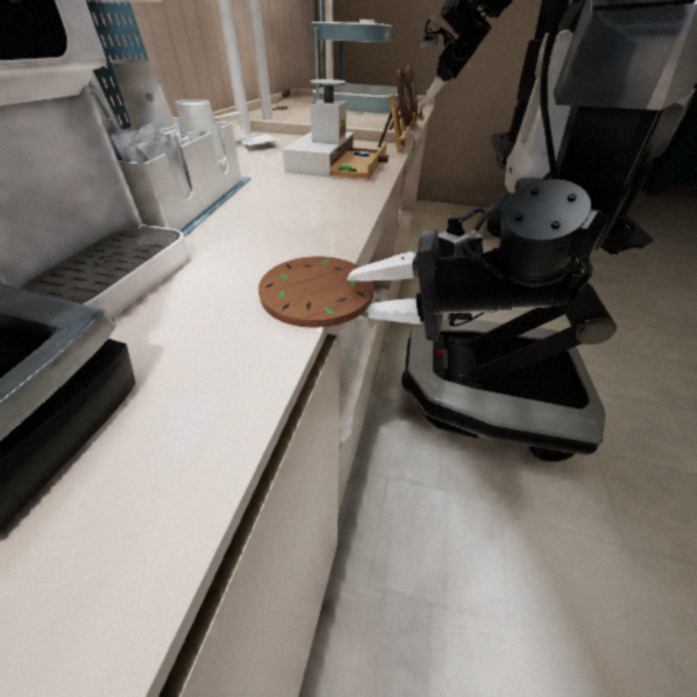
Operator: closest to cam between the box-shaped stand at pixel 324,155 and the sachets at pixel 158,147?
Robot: the sachets
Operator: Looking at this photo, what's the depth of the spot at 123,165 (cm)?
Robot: 42.5cm
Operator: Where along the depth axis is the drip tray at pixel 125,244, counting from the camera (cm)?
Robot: 42.0cm
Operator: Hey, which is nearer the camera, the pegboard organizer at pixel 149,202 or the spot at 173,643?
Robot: the spot at 173,643
